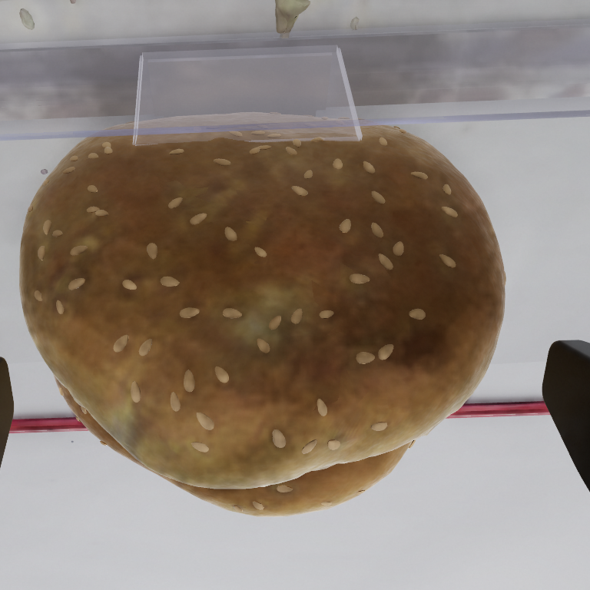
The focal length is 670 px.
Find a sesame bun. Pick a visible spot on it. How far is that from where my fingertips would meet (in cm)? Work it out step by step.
Where the fingertips would meet: pixel (278, 379), depth ~ 10.8 cm
Sesame bun: pixel (274, 299), depth ~ 9.9 cm
Forward = object depth - fingertip depth = 9.9 - 10.8 = -0.9 cm
Right of the fingertips ~ -0.1 cm
Down from the fingertips ~ -1.3 cm
Straight-line distance = sqrt(forward**2 + right**2 + down**2) = sqrt((-0.9)**2 + (-0.1)**2 + (-1.3)**2) = 1.6 cm
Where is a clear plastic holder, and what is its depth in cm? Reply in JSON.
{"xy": [100, 85], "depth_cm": 13.3}
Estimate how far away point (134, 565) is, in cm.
43.8
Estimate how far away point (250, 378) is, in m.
0.094
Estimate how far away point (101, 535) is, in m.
0.390
